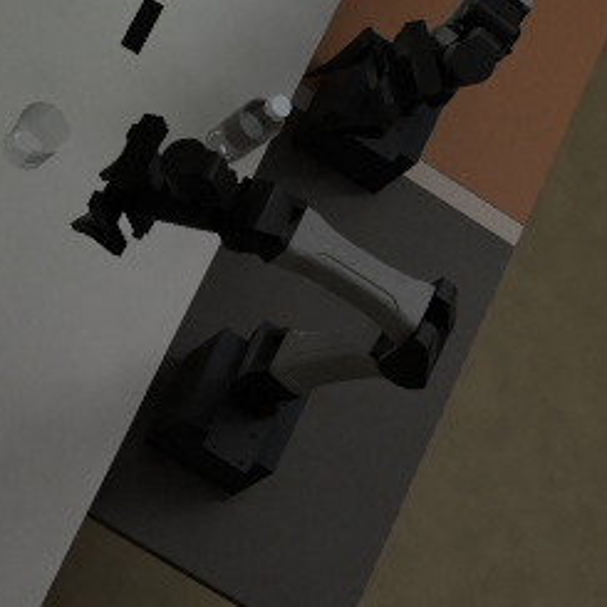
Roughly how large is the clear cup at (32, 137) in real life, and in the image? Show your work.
True size ≈ 8.8 cm
Edge pixels: (9, 161), (59, 111)
Size in the image = sqrt((59 - 9)^2 + (161 - 111)^2) = 71 px
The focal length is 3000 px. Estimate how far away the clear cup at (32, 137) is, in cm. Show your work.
Depth = focal length * true size / size in the image = 3000 * 8.8 / 71 = 371.8 cm
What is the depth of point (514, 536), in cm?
479.8
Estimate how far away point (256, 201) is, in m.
3.410
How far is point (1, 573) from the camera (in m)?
3.634
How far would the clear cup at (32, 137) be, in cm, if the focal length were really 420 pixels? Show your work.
Depth = focal length * true size / size in the image = 420 * 8.8 / 71 = 52.1 cm
